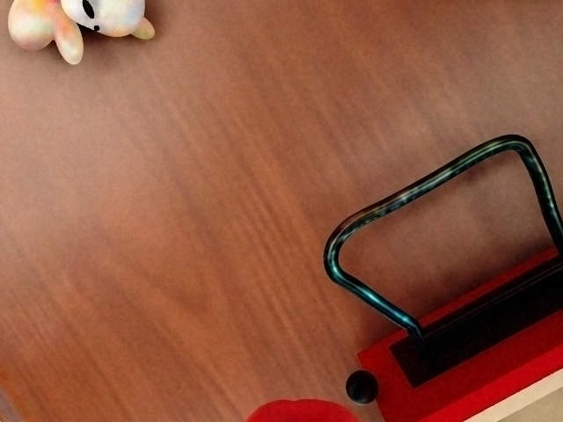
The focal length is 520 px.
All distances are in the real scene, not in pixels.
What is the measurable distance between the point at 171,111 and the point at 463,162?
5.45 inches

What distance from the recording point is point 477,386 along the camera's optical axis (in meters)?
0.18

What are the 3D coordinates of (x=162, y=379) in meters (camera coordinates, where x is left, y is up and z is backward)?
(0.061, -0.087, -0.270)

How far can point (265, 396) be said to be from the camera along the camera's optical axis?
0.27m

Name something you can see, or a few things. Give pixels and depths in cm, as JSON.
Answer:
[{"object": "drawer", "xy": [519, 320], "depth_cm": 20.8}]

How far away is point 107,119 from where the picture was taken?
10.11 inches

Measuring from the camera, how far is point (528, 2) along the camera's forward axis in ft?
0.83

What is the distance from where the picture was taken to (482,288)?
0.26 m

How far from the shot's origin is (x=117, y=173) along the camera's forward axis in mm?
259

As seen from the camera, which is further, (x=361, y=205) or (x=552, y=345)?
(x=361, y=205)

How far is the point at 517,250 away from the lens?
265 mm

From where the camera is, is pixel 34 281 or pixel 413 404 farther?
pixel 34 281

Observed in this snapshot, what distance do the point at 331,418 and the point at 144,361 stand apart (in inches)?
6.30

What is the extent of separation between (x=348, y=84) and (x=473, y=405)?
0.15 meters

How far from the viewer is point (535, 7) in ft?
0.83

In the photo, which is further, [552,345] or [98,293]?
[98,293]

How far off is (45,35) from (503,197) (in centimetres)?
23.1

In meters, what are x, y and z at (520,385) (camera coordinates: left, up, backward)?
(-0.084, -0.061, -0.183)
